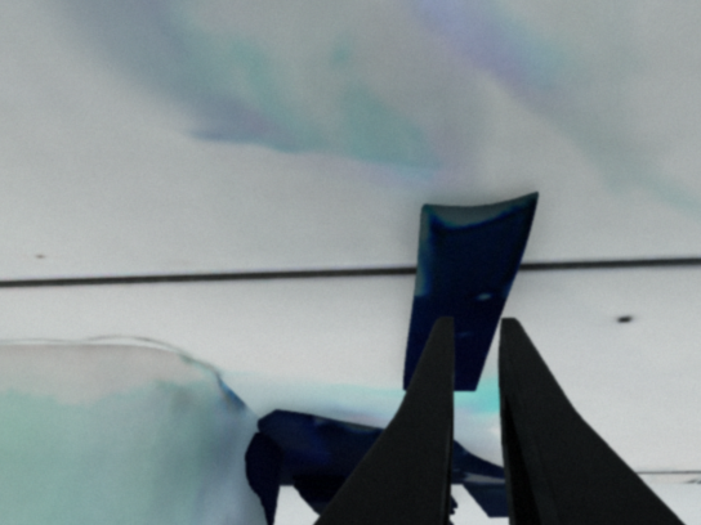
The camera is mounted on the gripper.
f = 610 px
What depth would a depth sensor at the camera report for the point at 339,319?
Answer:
~16.6 cm
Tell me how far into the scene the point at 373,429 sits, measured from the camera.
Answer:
~23.4 cm
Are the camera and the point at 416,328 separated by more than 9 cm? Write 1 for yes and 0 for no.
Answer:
1
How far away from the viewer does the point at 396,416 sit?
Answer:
~9.1 cm
